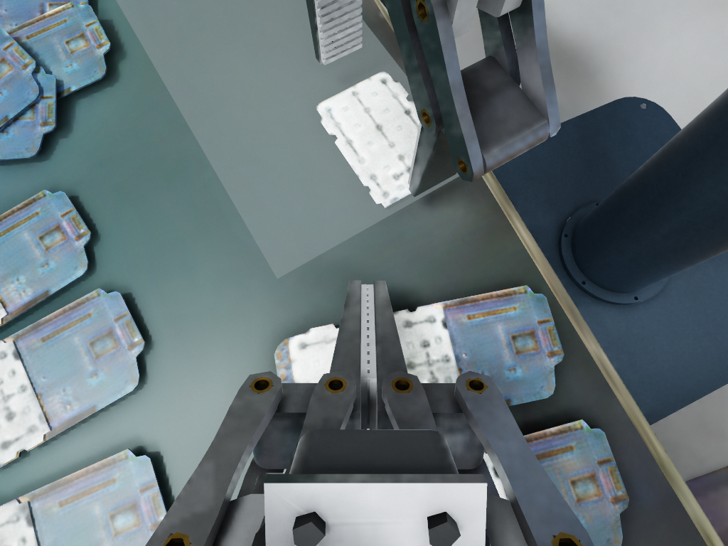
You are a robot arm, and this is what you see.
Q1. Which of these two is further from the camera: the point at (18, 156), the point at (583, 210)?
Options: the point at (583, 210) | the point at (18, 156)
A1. the point at (583, 210)

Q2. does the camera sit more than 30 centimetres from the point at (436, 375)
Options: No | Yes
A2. No

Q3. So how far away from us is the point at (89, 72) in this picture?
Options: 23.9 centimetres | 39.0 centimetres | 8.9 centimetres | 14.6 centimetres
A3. 23.9 centimetres

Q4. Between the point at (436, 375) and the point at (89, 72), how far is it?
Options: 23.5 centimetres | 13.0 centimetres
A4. 23.5 centimetres

